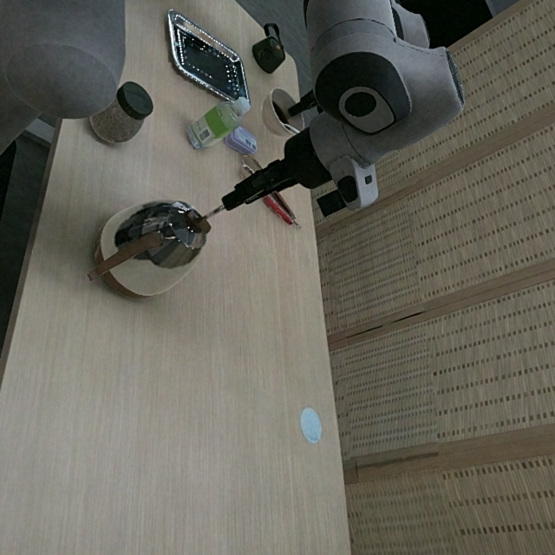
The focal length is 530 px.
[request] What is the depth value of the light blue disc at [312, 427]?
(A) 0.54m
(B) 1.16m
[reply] B
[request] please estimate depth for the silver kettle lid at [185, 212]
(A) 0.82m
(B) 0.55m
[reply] A
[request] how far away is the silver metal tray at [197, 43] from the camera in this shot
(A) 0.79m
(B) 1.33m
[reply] B
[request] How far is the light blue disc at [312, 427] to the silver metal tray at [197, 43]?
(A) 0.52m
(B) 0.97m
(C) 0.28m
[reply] B
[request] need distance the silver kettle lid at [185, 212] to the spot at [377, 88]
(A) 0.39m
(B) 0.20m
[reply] A
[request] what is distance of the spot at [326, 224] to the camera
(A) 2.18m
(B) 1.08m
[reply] A
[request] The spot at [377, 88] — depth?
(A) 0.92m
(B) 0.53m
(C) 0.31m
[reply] B
